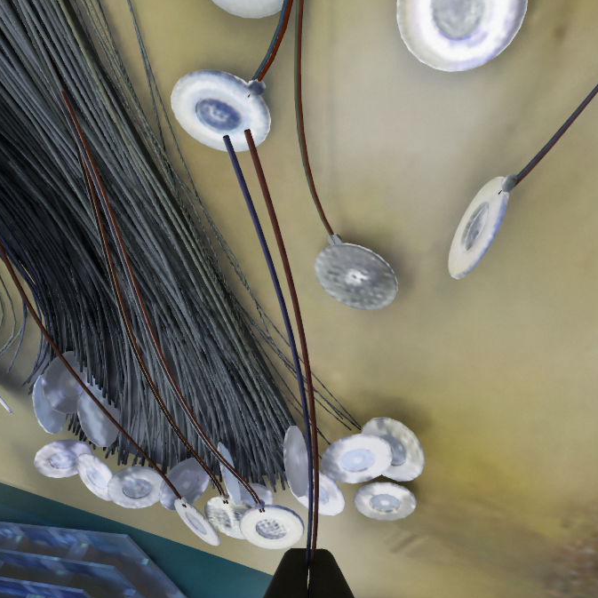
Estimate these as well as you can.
the white disc at (315, 504)/the spot at pixel (362, 500) farther from lens:
The spot at pixel (362, 500)
d(the white disc at (315, 504), the spot at pixel (139, 596)):
19.1 centimetres
front-most of the spot at pixel (123, 147), the spot at pixel (266, 4):
The spot at pixel (266, 4)
the spot at pixel (139, 596) vs the spot at pixel (235, 496) farther:
The spot at pixel (139, 596)
